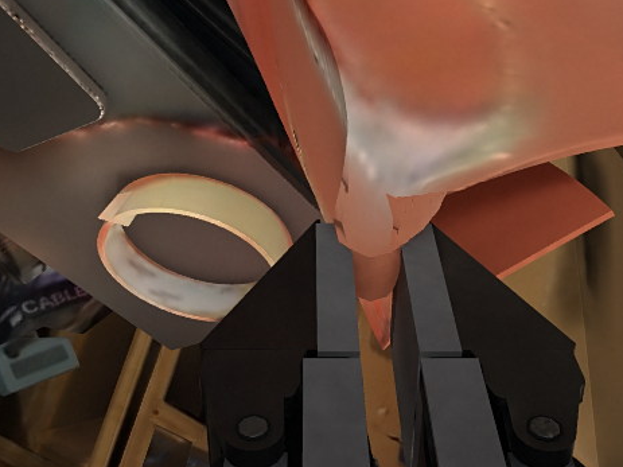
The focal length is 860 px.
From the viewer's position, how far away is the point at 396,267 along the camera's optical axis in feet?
0.48

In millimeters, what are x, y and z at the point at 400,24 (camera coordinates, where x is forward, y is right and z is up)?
(188, 19, 45)

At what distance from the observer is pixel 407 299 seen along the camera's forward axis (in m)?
0.14

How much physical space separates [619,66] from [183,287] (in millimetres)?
352

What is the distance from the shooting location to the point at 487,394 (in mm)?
114

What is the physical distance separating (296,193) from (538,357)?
1.011 ft

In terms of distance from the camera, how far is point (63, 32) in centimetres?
36.6

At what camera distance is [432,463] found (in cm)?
10.7

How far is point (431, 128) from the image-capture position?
6.54 inches

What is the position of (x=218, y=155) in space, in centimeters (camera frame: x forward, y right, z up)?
(41.2, -4.4, 3.7)

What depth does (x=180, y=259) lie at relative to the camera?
1.610ft

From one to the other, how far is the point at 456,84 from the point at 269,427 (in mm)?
93

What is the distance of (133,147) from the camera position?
1.372 ft

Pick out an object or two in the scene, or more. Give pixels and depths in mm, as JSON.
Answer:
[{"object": "masking tape roll", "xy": [185, 195], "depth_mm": 418}]

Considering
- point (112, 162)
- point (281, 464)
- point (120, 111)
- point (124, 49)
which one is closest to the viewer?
point (281, 464)

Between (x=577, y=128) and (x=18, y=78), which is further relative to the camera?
(x=18, y=78)

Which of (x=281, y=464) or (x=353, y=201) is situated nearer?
(x=281, y=464)

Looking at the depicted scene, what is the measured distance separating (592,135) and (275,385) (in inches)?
3.46
